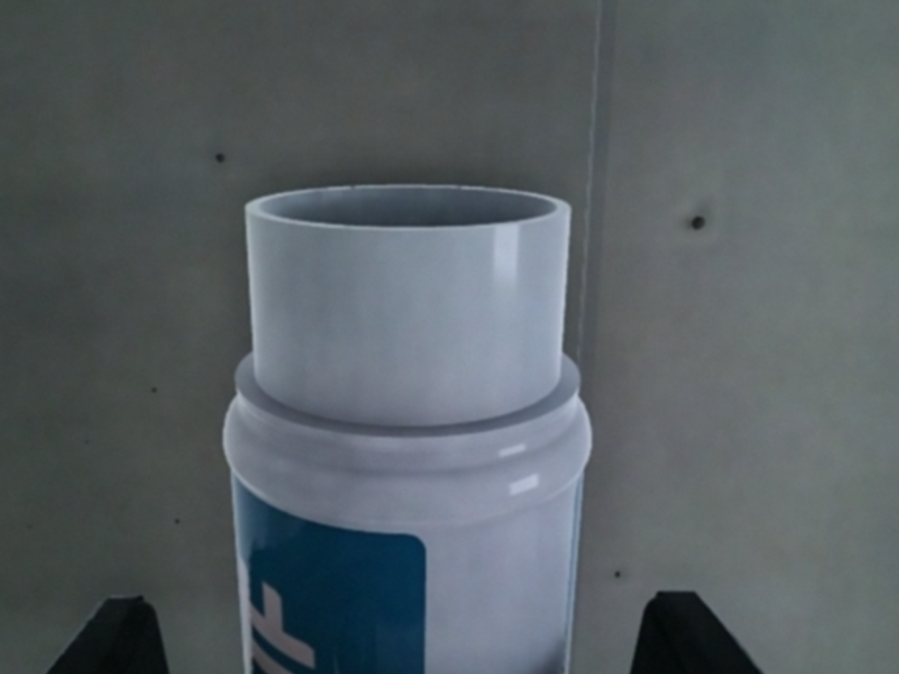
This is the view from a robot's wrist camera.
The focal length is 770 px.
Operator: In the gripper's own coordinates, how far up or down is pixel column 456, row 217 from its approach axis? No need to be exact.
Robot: Up by 2in
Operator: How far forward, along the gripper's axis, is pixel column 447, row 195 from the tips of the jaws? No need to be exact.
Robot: 1in
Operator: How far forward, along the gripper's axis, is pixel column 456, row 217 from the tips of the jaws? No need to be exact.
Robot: 1in
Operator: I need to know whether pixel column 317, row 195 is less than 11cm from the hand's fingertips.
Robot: Yes
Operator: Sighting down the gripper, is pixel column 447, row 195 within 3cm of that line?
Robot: No
